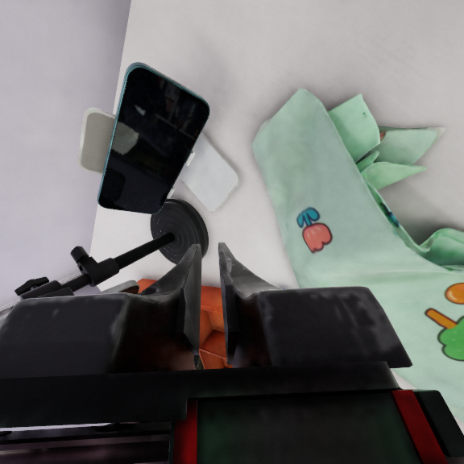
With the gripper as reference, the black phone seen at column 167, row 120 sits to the left.
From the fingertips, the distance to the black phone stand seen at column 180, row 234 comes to 6.6 inches.
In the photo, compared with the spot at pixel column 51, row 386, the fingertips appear higher.
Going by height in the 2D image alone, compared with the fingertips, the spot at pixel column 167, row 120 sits higher.
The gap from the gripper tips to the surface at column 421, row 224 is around 7.1 inches.
